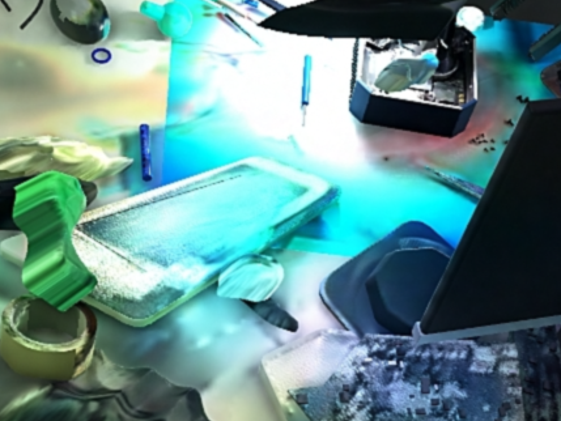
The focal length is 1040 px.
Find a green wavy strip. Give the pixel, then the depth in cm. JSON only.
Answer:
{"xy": [54, 279], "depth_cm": 86.8}

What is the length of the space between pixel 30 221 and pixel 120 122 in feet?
0.635

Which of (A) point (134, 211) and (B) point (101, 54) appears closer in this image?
(A) point (134, 211)

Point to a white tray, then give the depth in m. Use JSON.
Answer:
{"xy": [237, 209], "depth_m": 0.987}

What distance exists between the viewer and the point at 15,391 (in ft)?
2.688

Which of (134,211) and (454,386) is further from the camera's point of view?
(134,211)

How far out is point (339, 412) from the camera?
86.6 cm

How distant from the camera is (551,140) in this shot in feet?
2.111

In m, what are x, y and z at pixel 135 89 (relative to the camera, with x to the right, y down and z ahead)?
(-0.151, -0.126, 1.081)

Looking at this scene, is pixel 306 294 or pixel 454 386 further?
pixel 306 294

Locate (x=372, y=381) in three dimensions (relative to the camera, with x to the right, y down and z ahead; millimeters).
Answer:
(78, 146, 888)

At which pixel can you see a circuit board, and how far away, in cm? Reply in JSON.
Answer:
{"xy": [399, 417], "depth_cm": 87.1}

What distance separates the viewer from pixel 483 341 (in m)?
0.926

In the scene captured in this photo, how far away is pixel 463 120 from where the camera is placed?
3.561 ft

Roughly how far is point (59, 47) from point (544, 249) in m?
0.582

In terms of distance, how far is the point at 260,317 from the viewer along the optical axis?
0.938 m

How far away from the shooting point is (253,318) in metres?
0.938

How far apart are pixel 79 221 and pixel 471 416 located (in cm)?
39.1

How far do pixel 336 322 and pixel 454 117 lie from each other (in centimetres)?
26.5

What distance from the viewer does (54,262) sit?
86.9 cm
